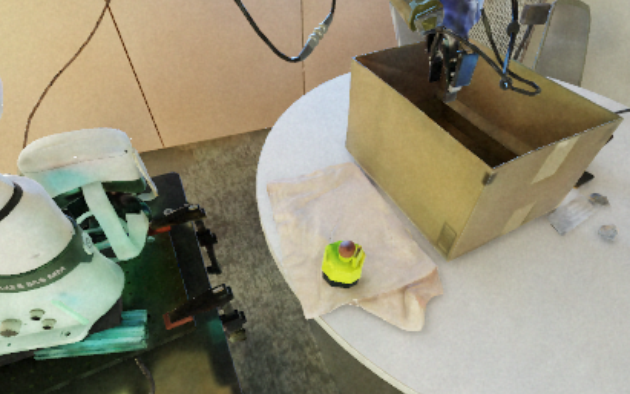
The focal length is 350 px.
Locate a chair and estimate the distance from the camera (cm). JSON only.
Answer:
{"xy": [554, 63], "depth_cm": 150.8}

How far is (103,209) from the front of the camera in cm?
64.1

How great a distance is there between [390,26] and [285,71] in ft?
2.30

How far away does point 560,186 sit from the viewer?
2.450 feet

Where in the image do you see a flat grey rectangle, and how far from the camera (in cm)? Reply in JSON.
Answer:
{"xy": [586, 209], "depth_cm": 84.2}

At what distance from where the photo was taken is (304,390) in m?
1.19

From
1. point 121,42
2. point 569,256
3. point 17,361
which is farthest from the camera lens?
point 121,42

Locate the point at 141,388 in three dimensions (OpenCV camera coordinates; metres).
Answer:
(-0.267, 0.304, 0.545)

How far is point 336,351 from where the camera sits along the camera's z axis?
1289 mm

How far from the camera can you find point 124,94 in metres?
1.94

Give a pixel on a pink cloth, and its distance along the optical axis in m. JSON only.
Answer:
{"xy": [311, 216], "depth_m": 0.820}

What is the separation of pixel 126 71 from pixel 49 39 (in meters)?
0.30

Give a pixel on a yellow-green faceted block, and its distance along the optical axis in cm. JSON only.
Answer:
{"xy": [341, 265], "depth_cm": 64.4}

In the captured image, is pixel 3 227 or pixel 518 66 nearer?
pixel 3 227

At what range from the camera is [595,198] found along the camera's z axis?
855mm

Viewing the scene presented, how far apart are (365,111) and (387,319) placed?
1.631 feet

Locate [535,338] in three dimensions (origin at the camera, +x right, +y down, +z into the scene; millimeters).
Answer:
(421, 267, 607)

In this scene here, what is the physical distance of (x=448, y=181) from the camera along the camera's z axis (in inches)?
25.75

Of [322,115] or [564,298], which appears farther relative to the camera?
[322,115]

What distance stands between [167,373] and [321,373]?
0.81m

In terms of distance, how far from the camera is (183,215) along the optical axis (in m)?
0.75
